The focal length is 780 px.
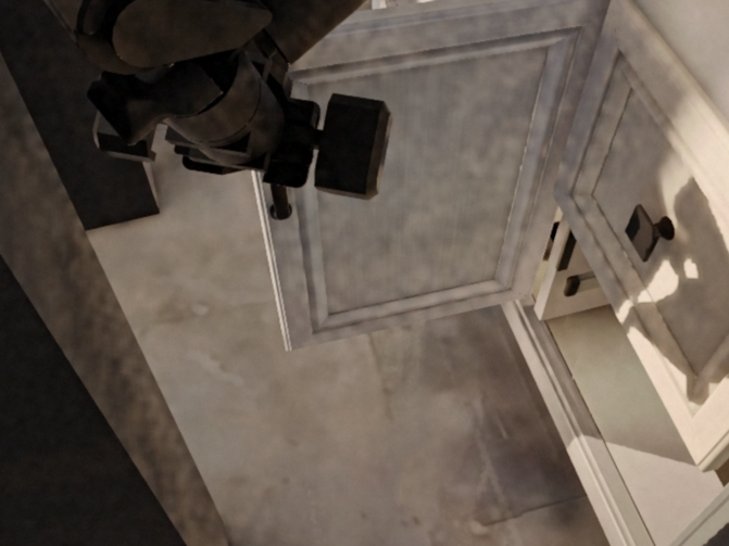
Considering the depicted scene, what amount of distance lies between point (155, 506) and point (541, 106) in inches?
16.76

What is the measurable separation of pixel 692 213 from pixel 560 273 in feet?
1.045

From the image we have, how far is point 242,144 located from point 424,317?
0.477 meters

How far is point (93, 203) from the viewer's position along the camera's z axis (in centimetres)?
120.8

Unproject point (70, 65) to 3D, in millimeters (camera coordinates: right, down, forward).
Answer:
(-376, -266, 1003)

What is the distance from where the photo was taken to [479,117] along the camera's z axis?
0.641 meters

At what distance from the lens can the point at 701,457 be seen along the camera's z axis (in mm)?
549

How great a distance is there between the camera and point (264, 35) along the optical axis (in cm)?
39.0

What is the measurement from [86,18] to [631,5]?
1.221 feet

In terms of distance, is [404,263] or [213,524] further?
[213,524]

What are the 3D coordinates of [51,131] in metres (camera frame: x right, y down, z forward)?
(-0.428, -0.194, 1.078)

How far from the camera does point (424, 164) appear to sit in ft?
2.211

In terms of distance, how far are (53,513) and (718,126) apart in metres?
0.467

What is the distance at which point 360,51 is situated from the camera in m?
0.543

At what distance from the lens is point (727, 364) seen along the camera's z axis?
19.55 inches

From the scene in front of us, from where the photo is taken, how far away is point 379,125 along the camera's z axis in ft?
1.576

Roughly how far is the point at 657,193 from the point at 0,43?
0.796 meters

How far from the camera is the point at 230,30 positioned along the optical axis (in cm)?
35.1

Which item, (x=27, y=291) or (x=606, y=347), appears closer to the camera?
(x=27, y=291)

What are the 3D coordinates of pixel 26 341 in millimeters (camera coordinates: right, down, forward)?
(-147, 29, 346)

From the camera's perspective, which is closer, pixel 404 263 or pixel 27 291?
pixel 27 291

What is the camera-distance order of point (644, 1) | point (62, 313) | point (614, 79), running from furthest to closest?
point (614, 79) → point (644, 1) → point (62, 313)

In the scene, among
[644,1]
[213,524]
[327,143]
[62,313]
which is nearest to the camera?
[62,313]
